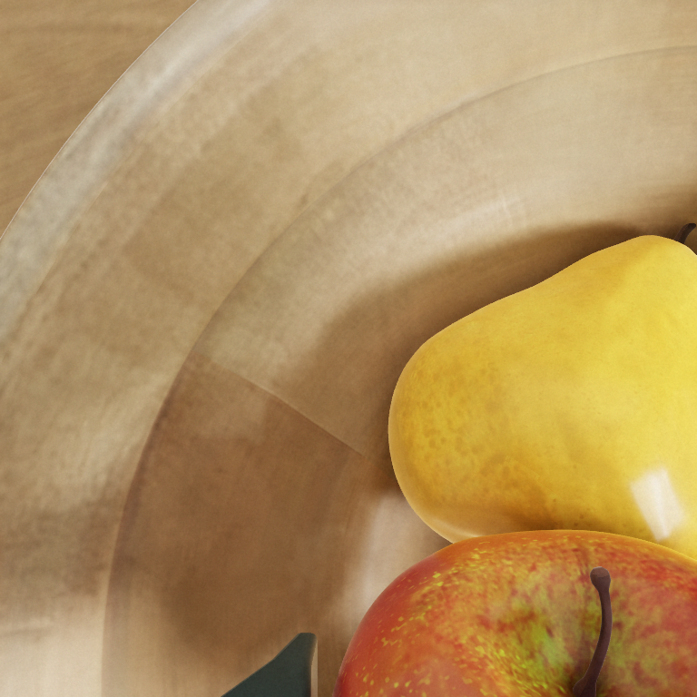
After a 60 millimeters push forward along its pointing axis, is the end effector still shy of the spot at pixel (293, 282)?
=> no
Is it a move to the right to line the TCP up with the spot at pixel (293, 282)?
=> no
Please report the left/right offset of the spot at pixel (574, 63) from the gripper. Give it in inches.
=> Looks like 0.4 inches right.
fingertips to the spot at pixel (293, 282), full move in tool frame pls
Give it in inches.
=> It's 1.9 inches left, 3.1 inches up and 0.9 inches forward.
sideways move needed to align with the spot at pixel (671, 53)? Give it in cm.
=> 3.2 centimeters right, roughly.
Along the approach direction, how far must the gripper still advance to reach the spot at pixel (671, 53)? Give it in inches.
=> That'd be 0.7 inches.
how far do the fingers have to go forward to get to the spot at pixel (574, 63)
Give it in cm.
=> Around 1.5 centimeters to go.
